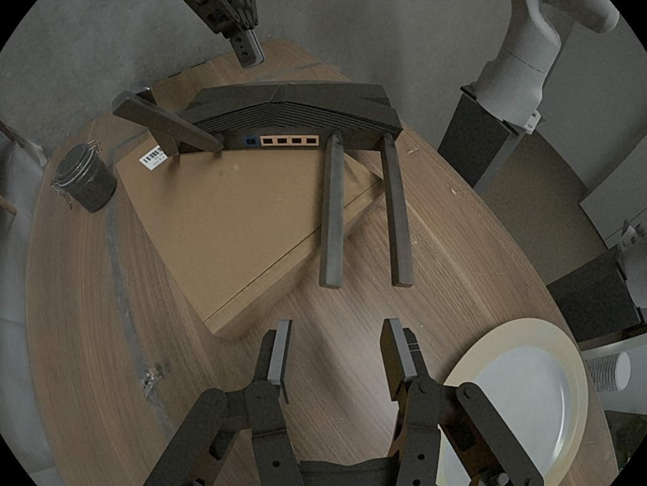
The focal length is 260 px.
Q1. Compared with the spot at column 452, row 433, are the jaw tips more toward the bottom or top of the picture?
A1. Top.

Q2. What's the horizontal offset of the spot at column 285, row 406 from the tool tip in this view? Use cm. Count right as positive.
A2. -4.3

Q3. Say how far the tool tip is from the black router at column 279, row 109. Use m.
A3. 0.230

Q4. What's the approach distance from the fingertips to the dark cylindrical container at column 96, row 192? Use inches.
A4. 7.5

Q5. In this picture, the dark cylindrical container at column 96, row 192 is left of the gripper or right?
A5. left

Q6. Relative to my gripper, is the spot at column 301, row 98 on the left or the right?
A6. left

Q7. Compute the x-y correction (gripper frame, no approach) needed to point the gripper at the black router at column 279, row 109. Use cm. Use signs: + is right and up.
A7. -5.4, 10.9

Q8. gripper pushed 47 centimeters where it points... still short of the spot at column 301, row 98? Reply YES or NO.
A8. NO.

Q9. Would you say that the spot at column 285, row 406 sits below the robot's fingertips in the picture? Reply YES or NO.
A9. YES.

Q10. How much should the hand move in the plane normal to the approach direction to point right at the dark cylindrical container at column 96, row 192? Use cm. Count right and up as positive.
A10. -34.5, 3.7

